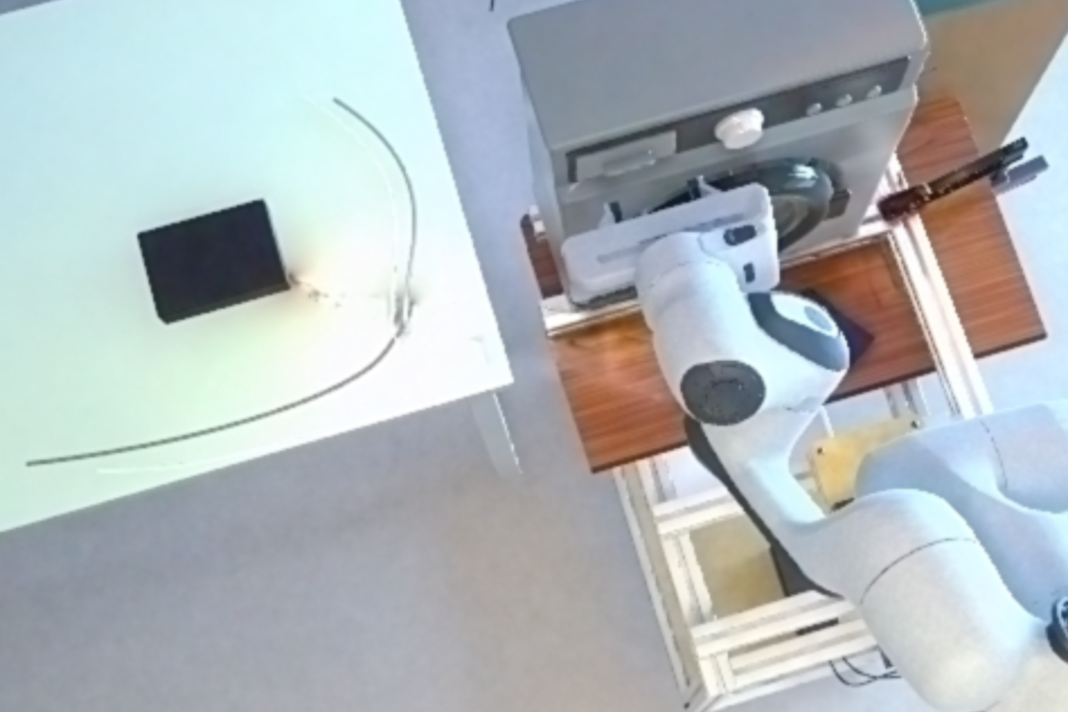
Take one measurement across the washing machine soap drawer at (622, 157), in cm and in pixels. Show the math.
Physical size ≈ 10.1 cm
Edges: (576, 171), (675, 143)
Size in pixels = √((675 - 576)² + (171 - 143)²) = 103 px
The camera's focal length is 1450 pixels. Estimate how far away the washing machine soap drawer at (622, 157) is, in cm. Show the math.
Depth = focal length × physical size / size in pixels = 1450 × 10.1 / 103 = 142.2 cm
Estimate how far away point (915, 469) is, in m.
1.344
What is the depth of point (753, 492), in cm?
128.6
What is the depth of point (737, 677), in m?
1.781
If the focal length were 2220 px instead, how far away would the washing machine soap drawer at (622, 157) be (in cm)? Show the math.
Depth = focal length × physical size / size in pixels = 2220 × 10.1 / 103 = 217.7 cm
